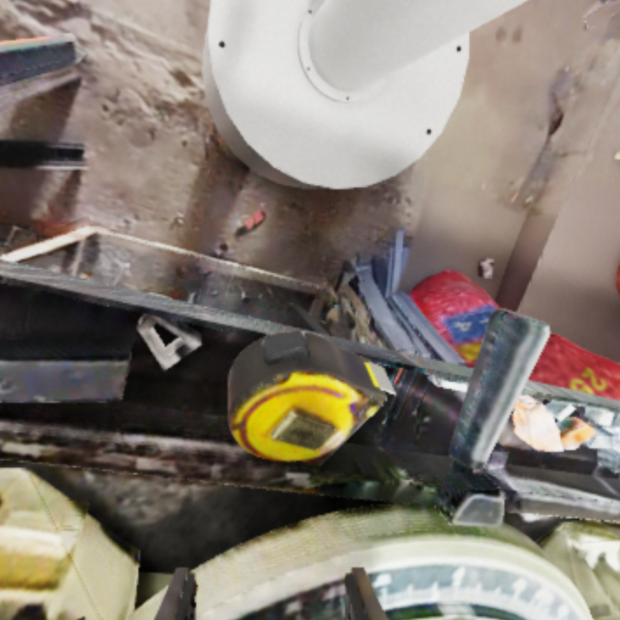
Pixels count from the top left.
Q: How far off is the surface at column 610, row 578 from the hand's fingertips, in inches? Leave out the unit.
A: 12.3
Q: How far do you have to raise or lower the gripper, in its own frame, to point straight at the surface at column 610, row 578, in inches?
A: down: 3.9
